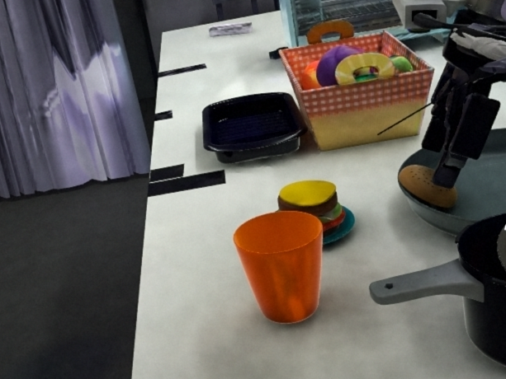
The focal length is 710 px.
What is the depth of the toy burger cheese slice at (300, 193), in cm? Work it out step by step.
Actual size ≈ 6.1 cm
Edges: (279, 193), (334, 193)
Apparent size = 334 - 279 = 55 px
Depth = focal length · actual size / apparent size = 710 · 6.1 / 55 = 78.7 cm
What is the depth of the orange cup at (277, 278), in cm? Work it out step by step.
Actual size ≈ 10.0 cm
Edges: (277, 211), (277, 322)
Apparent size = 322 - 211 = 111 px
Depth = focal length · actual size / apparent size = 710 · 10.0 / 111 = 64.0 cm
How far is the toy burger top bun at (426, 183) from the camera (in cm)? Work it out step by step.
Actual size ≈ 6.4 cm
Edges: (403, 168), (455, 203)
Apparent size = √((455 - 403)² + (203 - 168)²) = 63 px
Depth = focal length · actual size / apparent size = 710 · 6.4 / 63 = 72.1 cm
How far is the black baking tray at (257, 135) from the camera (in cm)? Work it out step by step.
Actual size ≈ 14.8 cm
Edges: (203, 135), (302, 118)
Apparent size = √((302 - 203)² + (135 - 118)²) = 100 px
Depth = focal length · actual size / apparent size = 710 · 14.8 / 100 = 105.1 cm
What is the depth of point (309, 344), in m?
0.592
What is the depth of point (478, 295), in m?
0.511
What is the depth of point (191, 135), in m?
1.157
